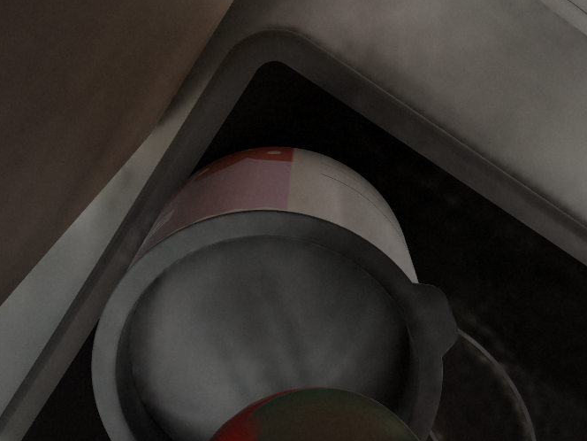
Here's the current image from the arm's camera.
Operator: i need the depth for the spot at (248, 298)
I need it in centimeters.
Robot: 17.0 centimetres.
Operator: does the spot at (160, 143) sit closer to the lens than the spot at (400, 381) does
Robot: No.
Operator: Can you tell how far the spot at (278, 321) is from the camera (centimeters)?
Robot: 17.1 centimetres.
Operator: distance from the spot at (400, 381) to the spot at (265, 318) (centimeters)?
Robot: 2.9 centimetres.
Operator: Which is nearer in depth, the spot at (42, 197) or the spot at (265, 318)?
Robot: The spot at (42, 197).
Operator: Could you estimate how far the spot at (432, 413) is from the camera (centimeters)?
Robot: 16.4 centimetres.
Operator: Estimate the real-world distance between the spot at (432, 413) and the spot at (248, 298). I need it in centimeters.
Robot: 4.0 centimetres.
